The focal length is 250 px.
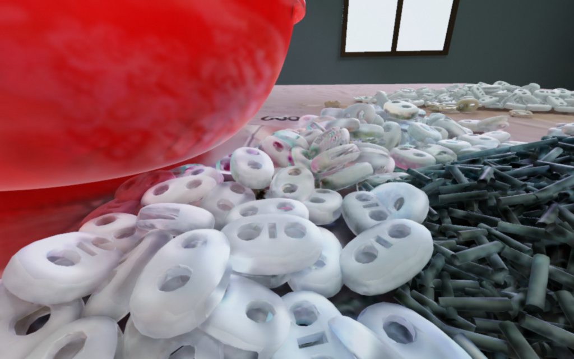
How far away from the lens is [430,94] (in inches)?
14.48

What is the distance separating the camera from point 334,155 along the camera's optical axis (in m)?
0.10

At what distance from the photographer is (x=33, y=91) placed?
0.188ft

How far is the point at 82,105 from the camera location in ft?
0.21

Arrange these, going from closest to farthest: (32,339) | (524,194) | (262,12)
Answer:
(32,339) → (524,194) → (262,12)

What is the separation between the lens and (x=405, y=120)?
0.481ft

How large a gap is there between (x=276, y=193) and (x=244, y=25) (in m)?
0.06

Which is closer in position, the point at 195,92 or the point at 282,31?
the point at 195,92

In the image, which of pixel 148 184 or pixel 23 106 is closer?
pixel 23 106

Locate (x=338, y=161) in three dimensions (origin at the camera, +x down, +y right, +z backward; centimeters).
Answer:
(-0.7, 1.9, -9.1)

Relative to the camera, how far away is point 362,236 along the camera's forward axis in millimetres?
59

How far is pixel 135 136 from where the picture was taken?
81mm

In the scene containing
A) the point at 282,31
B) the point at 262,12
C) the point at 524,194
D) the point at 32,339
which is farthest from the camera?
the point at 282,31

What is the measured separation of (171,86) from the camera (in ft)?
0.25

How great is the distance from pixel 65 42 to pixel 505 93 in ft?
1.36

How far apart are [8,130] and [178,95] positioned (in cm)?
4.1

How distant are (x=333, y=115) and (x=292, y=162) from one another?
68 mm

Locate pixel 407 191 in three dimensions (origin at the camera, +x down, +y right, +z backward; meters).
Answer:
(0.003, 0.033, -0.068)

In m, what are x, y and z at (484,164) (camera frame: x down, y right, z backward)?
(-0.005, 0.068, -0.086)

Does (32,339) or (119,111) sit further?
(119,111)

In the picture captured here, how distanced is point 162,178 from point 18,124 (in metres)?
0.04

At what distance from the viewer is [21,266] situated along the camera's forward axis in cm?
4.2

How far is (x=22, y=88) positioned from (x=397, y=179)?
107 mm
